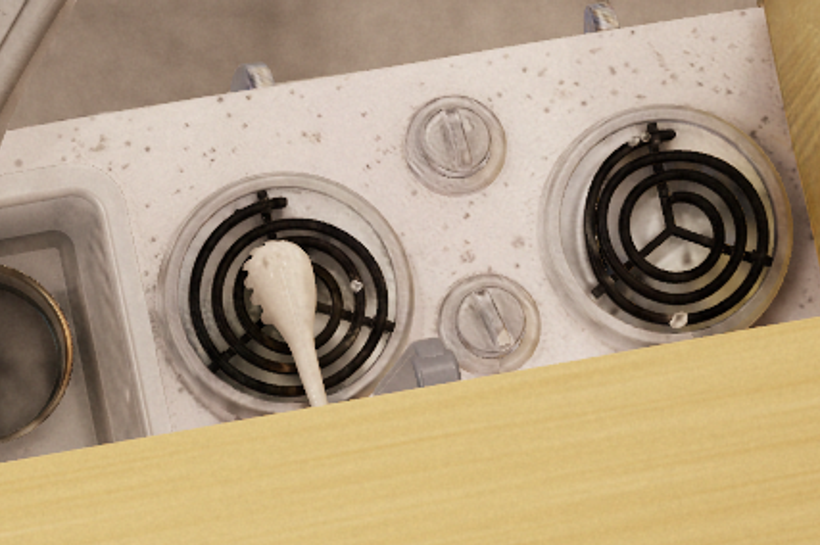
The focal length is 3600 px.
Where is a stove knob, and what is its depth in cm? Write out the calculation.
Location: (496, 319)
Edges: (455, 321), (526, 321)
Span in pixels = 526 - 455 = 71 px
Actual span: about 3.7 cm
Distance = focal length * actual span / span in pixels = 3600 * 3.7 / 71 = 187.6 cm
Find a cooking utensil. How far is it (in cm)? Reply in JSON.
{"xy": [269, 281], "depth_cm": 180.9}
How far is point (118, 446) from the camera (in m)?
1.378
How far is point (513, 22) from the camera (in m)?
2.510
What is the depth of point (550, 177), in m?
1.863
